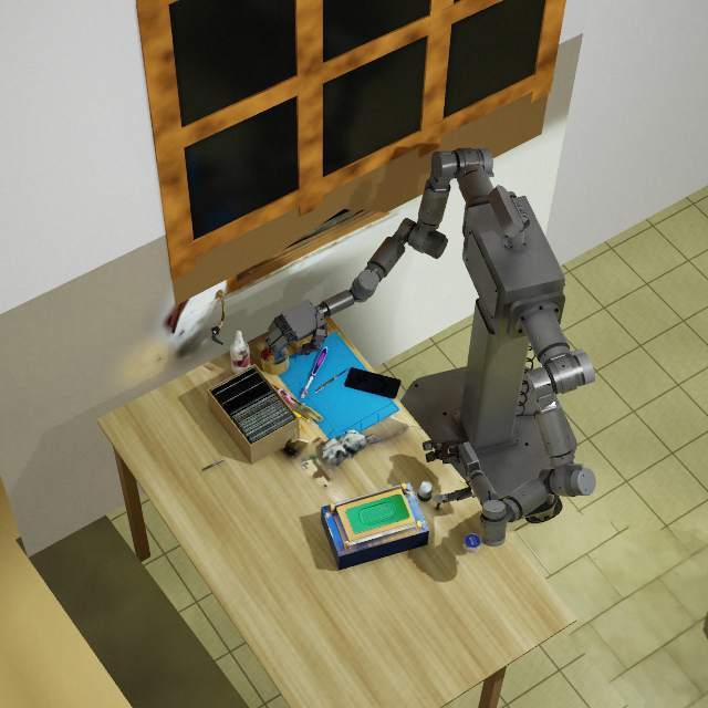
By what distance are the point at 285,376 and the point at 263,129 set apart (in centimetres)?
77.6

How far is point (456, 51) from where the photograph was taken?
4.465 metres

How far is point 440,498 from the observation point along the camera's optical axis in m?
4.115

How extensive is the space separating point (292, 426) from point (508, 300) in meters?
0.744

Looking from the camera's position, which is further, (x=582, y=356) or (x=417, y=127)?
(x=417, y=127)

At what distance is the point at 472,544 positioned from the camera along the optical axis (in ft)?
13.722

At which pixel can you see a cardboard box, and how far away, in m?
[266,444], 4.314 m

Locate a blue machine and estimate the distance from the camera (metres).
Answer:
[337, 527], 4.136 metres

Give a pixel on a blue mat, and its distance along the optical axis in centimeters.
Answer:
[346, 409], 446.6 centimeters

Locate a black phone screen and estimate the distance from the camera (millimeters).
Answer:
(371, 381), 4520 millimeters

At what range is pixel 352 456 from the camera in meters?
4.362

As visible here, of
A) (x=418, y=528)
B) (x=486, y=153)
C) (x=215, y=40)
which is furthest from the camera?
(x=486, y=153)

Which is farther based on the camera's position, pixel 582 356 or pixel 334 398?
pixel 334 398

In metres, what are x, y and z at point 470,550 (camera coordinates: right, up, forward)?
(0.327, -0.550, 4.183)

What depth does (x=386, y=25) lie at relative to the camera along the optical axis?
4.190 meters

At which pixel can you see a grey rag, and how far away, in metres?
[340, 449], 4.339 metres

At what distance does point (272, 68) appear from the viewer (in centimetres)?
403.3

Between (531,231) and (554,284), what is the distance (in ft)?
0.597

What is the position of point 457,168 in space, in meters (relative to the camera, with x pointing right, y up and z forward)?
(0.305, 0.546, 4.399)

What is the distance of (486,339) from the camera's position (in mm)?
4394

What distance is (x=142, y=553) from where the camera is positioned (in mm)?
5025

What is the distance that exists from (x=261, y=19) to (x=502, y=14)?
0.922 meters
